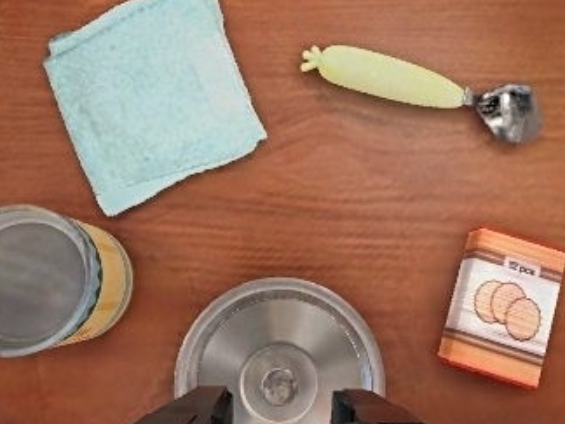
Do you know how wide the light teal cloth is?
About 10 centimeters.
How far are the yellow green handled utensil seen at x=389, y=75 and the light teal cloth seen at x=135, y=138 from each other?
About 15 centimeters.
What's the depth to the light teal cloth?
About 23 centimeters.
